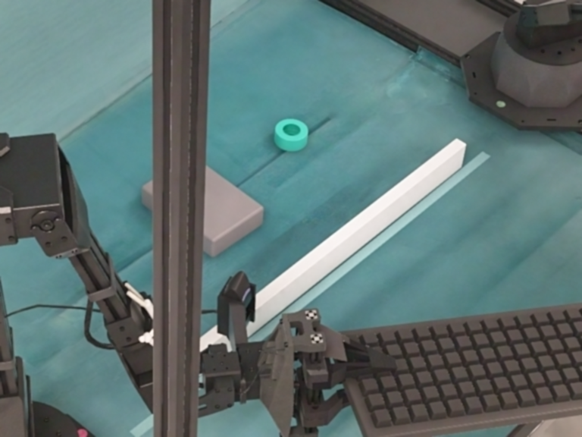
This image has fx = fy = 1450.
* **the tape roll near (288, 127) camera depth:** 1.93 m
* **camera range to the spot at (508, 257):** 1.80 m
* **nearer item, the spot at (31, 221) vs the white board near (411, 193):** the spot at (31, 221)
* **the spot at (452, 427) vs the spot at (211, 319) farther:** the spot at (211, 319)
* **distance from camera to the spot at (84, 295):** 1.70 m
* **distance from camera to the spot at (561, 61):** 1.91 m
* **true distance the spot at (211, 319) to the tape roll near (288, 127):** 0.35 m
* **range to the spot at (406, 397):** 1.40 m
